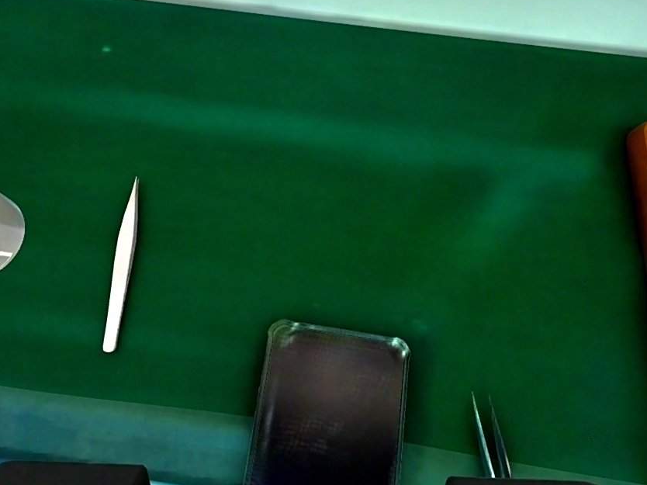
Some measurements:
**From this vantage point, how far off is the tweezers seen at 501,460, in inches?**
8.1 inches

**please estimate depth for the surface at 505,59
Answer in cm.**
28.6 centimetres

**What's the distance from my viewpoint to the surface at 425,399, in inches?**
8.6 inches

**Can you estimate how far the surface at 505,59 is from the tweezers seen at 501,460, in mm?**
266 millimetres

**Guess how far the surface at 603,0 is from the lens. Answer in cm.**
29.4 centimetres

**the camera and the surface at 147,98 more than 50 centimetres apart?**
No

